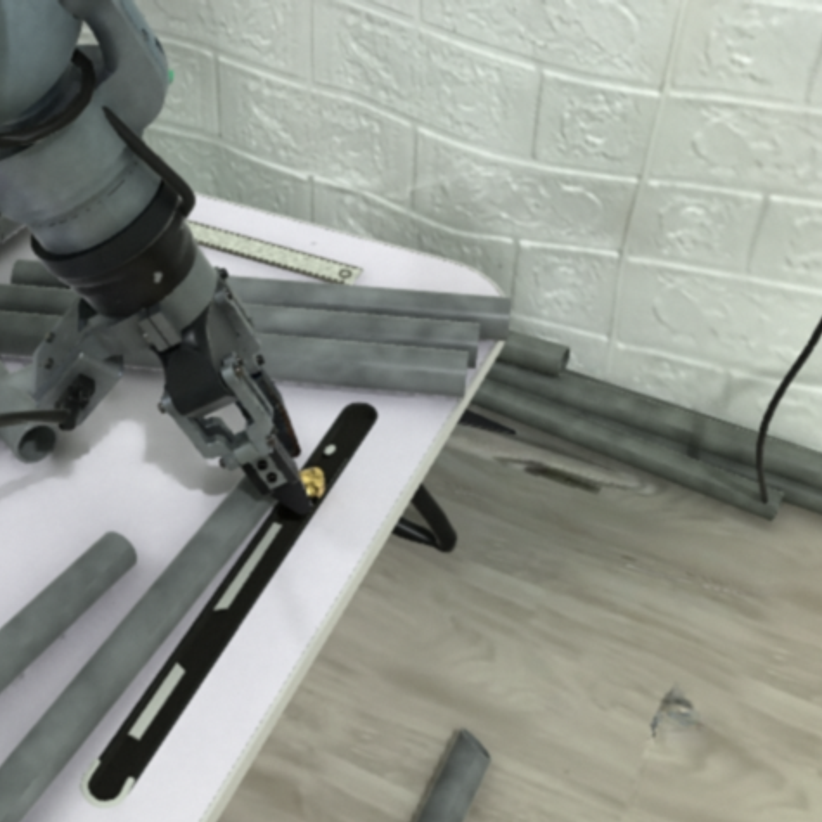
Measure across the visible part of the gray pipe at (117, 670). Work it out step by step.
Real size ≈ 2.2 cm
Endpoints: (95, 651), (131, 681)
Size in the image = √((131 - 95)² + (681 - 651)²) = 47 px
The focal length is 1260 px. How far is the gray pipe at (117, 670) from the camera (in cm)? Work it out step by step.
Depth = focal length · real size / size in the image = 1260 · 2.2 / 47 = 59.0 cm
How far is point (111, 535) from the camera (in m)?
0.628
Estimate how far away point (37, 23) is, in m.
0.456
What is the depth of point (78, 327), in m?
0.580
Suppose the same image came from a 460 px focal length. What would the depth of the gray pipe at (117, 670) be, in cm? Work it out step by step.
Depth = focal length · real size / size in the image = 460 · 2.2 / 47 = 21.5 cm
